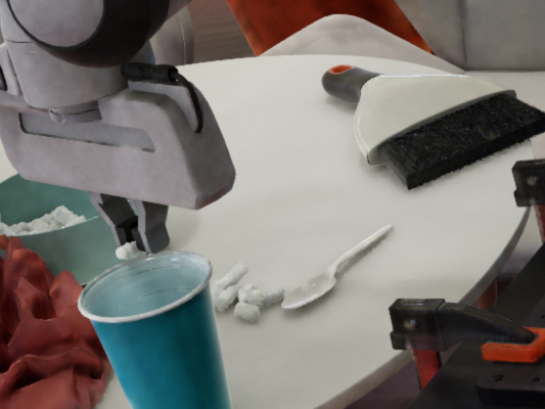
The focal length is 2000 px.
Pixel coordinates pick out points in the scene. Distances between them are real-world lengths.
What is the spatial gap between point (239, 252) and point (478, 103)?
0.259 metres

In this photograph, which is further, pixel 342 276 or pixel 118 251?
pixel 342 276

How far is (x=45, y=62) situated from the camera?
1.244 m

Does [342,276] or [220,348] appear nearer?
[220,348]

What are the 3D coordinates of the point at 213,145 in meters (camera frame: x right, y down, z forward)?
(-0.037, -0.036, 1.237)

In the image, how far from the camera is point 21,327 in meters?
1.453

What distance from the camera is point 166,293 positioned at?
4.544 feet

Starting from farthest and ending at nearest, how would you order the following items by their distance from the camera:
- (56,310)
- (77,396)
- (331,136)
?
(331,136) → (56,310) → (77,396)

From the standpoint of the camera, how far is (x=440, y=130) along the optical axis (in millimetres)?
1711

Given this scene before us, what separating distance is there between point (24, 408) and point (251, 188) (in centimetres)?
41.9

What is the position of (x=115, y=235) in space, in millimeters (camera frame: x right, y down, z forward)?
(-105, 21, 1340)

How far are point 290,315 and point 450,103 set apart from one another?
31.5cm

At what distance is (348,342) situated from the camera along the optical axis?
56.91 inches

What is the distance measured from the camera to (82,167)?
1312 millimetres

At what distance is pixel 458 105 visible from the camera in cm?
173.0

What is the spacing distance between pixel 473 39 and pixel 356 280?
4.057 ft

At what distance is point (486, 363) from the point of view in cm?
126.7
